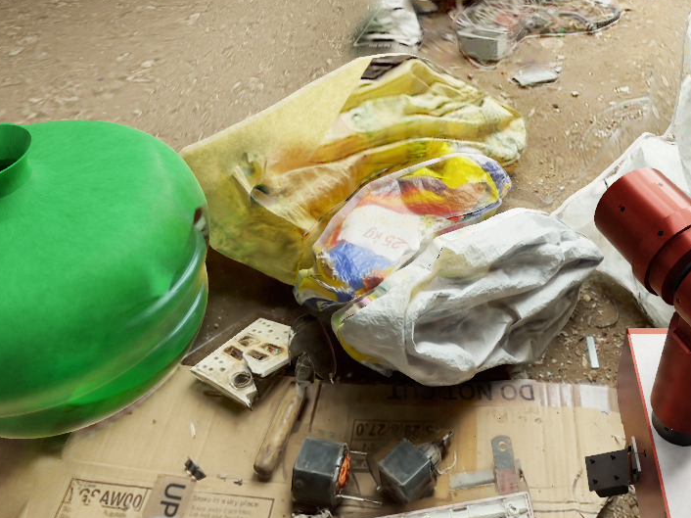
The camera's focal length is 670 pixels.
**Question:** how wide would u say the white sack at pixel <512, 259> is
**Answer:** Somewhere near 20.1 centimetres.

**Question:** If you measured from the camera, would the green plastic container or the white sack at pixel <512, 259> be closer?
**Answer:** Going with the green plastic container.

**Question:** Which sits further from the lens, the dark grey block at pixel <400, 478> or the off-white block at pixel <242, 378>?
**Answer:** The off-white block sits farther back.

**Question:** Give the 3D distance separating the white sack at pixel <512, 259> and the green plastic container at pixel <32, 340>.
**Answer:** The distance is about 57.5 centimetres.

